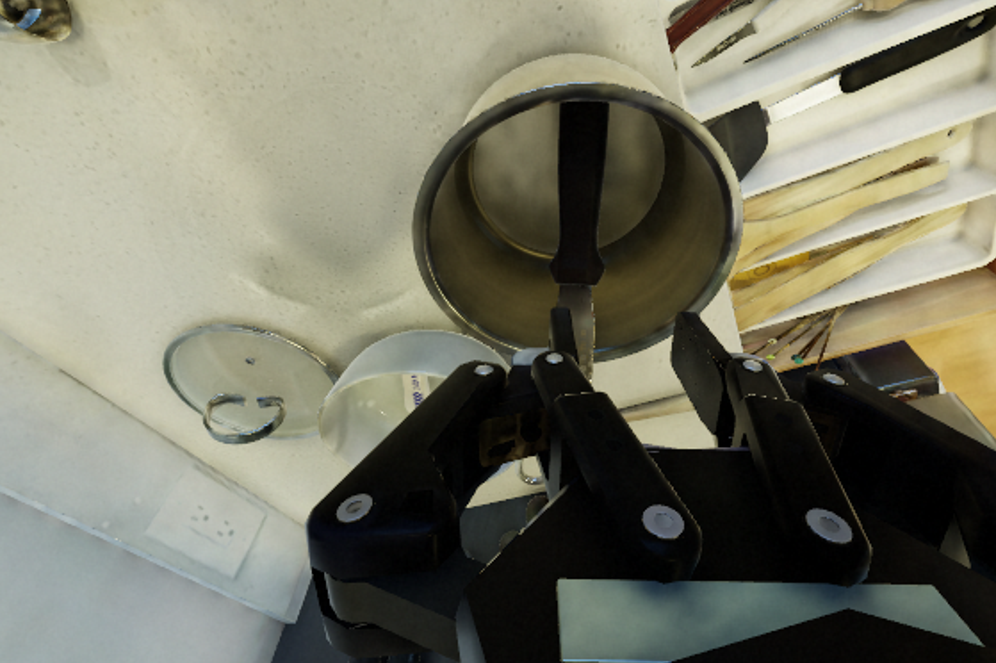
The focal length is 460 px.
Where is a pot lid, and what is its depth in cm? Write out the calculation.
Position in the image: (253, 396)
Edge pixels: (225, 443), (263, 329)
Span in the image = sqrt((263 - 225)^2 + (443 - 329)^2) = 120 px
True span: about 10.9 cm
Depth = focal length * true span / span in the image = 460 * 10.9 / 120 = 41.8 cm
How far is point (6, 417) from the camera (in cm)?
41.8
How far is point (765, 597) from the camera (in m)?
0.064
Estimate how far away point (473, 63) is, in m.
0.288
